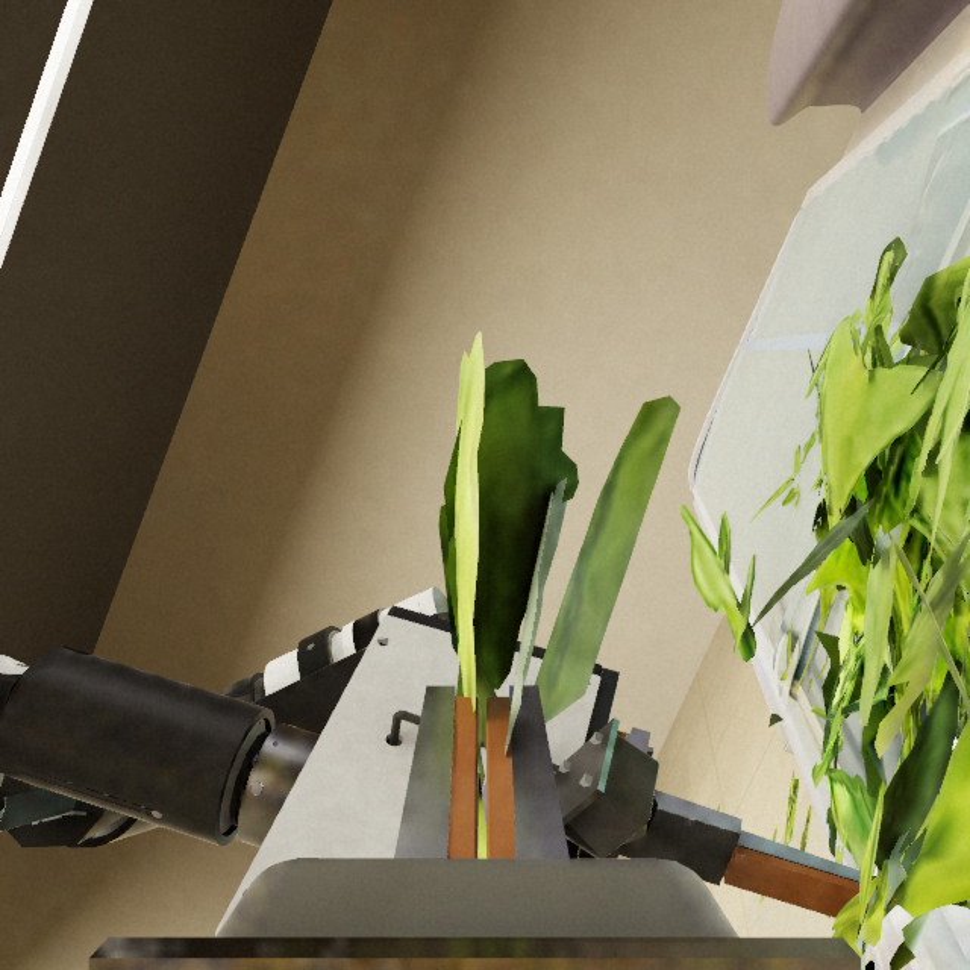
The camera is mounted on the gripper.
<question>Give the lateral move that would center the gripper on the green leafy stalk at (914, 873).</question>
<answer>right by 96 mm</answer>
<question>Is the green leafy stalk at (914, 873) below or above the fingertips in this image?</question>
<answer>below</answer>
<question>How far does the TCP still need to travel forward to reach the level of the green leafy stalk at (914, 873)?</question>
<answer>around 75 mm</answer>
